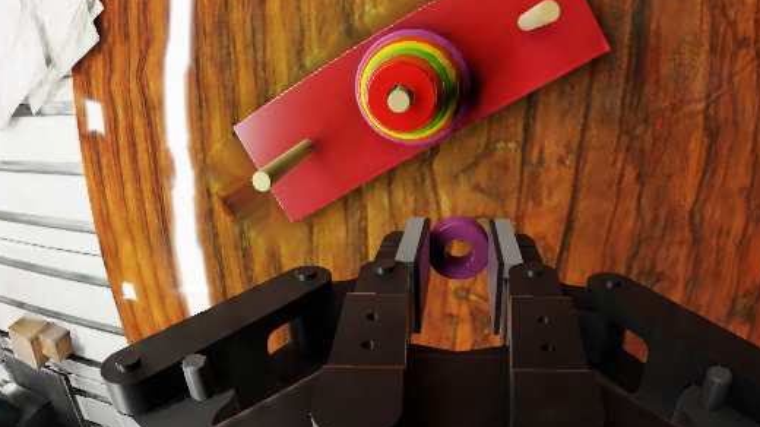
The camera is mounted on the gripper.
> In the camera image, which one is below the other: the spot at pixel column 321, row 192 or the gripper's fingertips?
The gripper's fingertips.
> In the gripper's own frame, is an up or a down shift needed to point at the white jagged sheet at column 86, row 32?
Up.
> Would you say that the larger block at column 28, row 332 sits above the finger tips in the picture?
No.
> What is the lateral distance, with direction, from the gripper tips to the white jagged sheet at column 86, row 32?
Left 216 mm.
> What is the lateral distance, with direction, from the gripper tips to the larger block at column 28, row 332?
Left 332 mm.
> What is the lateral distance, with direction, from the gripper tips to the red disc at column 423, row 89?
Left 13 mm.
